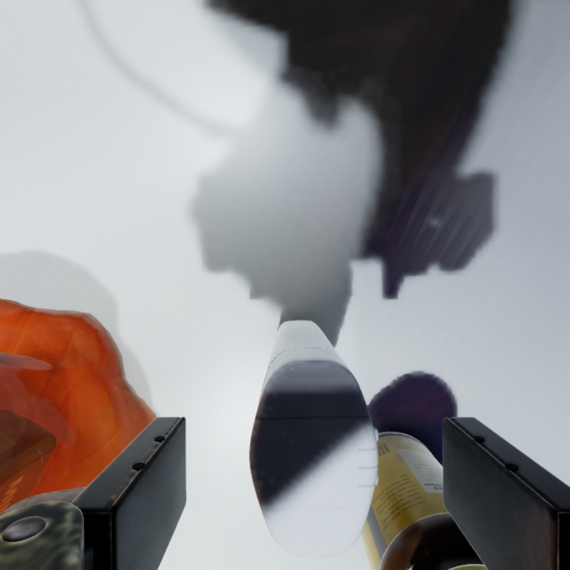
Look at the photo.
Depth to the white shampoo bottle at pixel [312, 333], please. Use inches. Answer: 5.6 inches.
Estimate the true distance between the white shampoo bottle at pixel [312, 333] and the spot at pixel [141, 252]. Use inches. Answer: About 4.6 inches apart.
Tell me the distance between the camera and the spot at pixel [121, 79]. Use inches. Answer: Approximately 8.1 inches.
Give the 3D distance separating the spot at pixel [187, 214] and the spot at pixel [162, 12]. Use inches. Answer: ~4.4 inches
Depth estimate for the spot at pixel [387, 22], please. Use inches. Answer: That's 8.1 inches.
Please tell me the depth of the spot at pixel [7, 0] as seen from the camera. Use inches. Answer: I'd estimate 8.2 inches.
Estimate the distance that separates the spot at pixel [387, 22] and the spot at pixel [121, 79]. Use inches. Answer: roughly 5.9 inches
